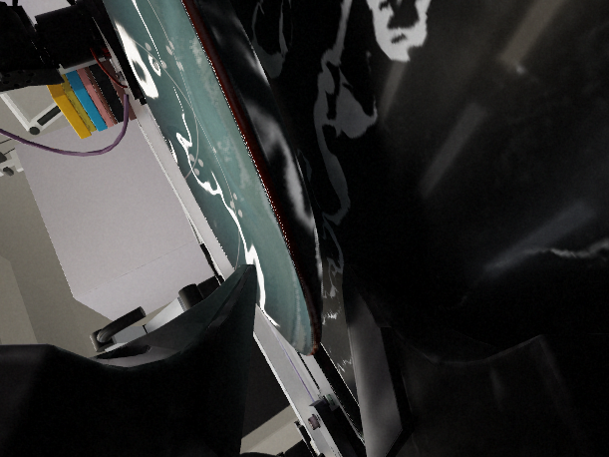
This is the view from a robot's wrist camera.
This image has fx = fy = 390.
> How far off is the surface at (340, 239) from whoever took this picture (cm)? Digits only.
14.6
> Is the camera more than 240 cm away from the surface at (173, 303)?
no
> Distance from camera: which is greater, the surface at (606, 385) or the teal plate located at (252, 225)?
teal plate located at (252, 225)
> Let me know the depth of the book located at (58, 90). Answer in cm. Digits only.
83.1
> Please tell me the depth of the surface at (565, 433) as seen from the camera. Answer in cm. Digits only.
3.1
